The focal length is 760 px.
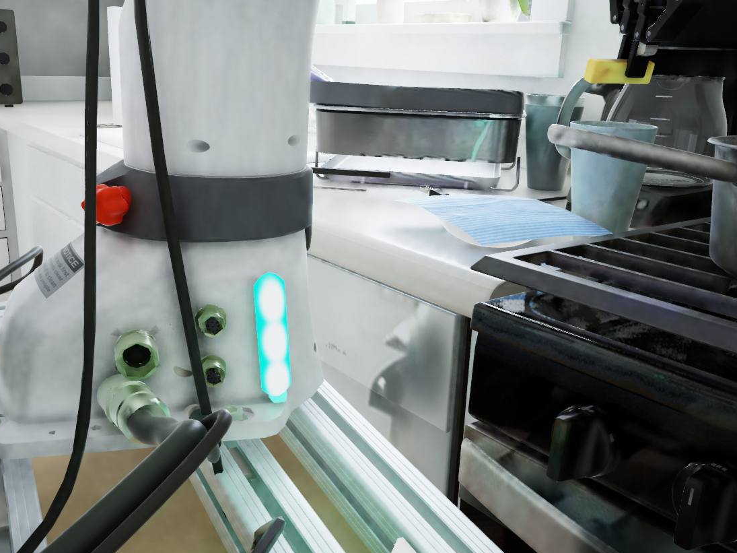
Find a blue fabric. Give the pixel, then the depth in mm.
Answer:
[518, 225], 754 mm

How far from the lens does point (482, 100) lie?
108.3 cm

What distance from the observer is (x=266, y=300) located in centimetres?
42.0

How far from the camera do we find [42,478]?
0.467 metres

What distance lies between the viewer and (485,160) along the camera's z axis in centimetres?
111.3

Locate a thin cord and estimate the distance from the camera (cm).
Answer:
(192,462), 26.6 cm

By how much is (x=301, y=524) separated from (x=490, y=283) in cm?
36.8

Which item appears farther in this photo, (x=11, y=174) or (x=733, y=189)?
(x=11, y=174)

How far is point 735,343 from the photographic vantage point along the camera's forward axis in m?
0.466

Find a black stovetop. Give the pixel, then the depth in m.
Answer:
(672,259), 0.680 m

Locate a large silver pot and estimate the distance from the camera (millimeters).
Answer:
(736, 181), 551 millimeters

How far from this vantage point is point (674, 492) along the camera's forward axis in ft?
1.620

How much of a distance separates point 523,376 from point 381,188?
605 mm

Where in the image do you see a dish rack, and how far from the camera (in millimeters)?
[344, 134], 1137 millimeters

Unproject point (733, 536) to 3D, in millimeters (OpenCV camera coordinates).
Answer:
(223, 159, 465)

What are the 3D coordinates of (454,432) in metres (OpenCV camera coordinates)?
(0.089, 0.161, 0.785)

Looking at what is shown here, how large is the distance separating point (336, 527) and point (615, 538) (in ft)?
0.763

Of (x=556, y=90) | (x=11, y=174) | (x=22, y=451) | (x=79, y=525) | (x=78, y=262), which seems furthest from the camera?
(x=11, y=174)

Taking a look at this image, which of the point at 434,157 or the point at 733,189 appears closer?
the point at 733,189

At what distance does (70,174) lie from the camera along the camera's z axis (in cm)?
172.5

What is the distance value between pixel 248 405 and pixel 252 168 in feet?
0.449

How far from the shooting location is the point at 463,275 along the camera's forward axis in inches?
28.35
